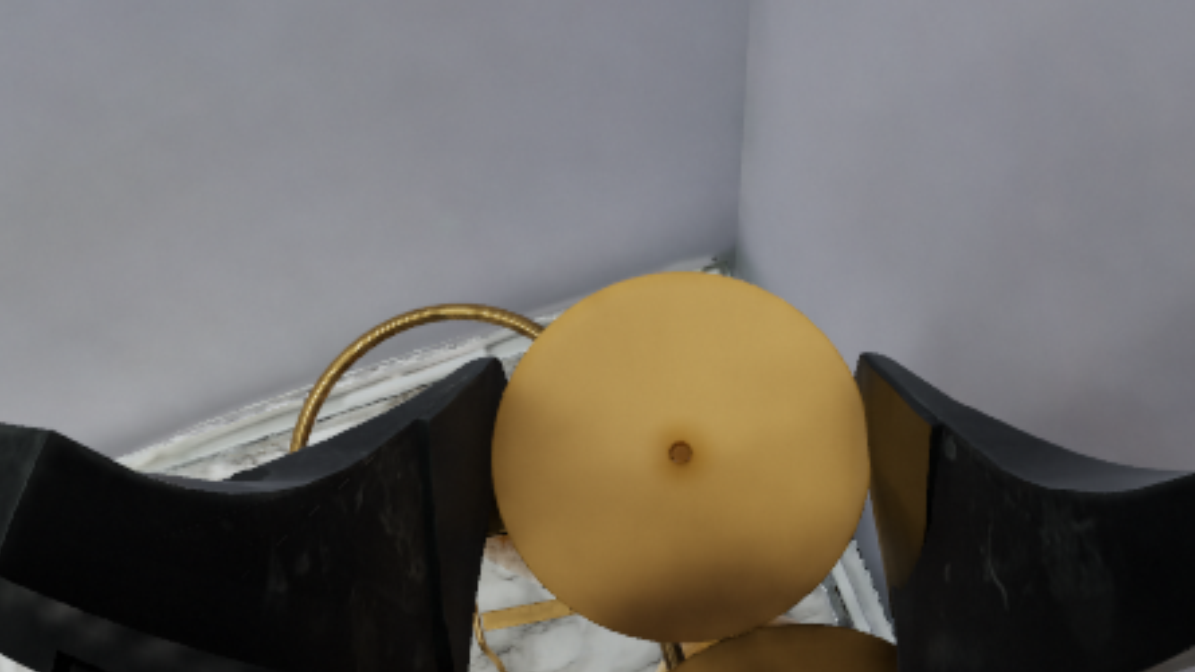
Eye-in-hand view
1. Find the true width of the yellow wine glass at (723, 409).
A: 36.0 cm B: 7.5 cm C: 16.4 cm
B
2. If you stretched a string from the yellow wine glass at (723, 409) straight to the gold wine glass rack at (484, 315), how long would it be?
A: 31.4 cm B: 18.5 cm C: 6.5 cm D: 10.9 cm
C
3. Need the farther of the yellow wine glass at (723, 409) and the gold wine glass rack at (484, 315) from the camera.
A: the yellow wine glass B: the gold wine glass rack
B
